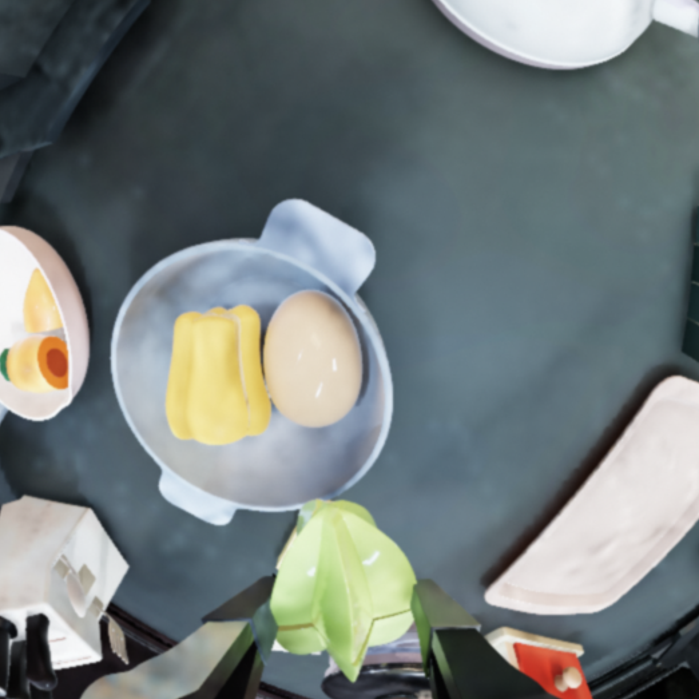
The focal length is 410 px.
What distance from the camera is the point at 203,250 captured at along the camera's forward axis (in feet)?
0.435

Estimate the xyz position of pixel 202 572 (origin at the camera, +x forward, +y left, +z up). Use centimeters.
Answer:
(28.6, 12.0, -18.2)

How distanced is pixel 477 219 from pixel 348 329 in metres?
0.078

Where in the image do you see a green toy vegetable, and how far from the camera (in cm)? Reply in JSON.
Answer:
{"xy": [320, 575], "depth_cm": 10.2}

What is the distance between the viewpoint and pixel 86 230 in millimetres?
187

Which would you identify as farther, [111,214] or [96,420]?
[96,420]

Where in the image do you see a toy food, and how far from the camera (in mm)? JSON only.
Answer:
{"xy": [215, 412], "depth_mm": 158}

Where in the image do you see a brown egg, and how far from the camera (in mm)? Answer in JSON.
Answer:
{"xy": [298, 329], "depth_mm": 156}

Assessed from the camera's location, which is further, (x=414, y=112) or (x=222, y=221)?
(x=222, y=221)

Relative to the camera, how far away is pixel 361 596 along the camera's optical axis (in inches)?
3.95

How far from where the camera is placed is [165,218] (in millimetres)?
182

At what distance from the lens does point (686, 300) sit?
179mm

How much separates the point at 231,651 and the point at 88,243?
0.668 ft

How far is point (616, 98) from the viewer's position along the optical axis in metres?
0.142

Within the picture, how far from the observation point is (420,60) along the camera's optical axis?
14.7cm

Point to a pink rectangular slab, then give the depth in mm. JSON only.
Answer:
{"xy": [684, 472], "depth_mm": 224}

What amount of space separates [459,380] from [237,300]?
117mm

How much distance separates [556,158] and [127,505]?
0.350 metres

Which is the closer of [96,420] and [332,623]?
[332,623]

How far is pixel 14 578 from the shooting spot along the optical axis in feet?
0.615

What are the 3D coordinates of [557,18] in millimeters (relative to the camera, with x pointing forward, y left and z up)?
(101, -75, 120)
